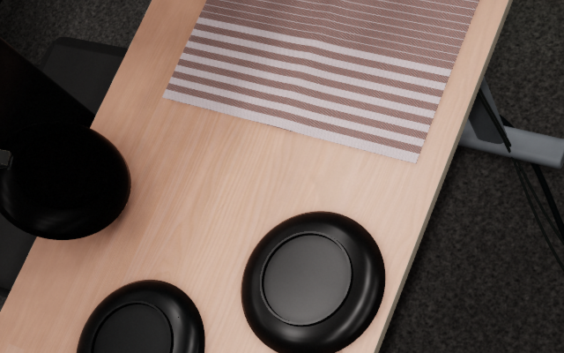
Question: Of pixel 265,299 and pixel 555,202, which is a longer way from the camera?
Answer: Pixel 555,202.

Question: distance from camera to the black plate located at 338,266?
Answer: 1.29 m.

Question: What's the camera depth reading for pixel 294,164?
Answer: 1.40 m.

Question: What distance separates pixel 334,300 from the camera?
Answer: 1.27 m.

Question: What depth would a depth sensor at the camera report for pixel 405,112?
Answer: 1.37 m.

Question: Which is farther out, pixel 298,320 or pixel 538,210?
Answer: Pixel 538,210.

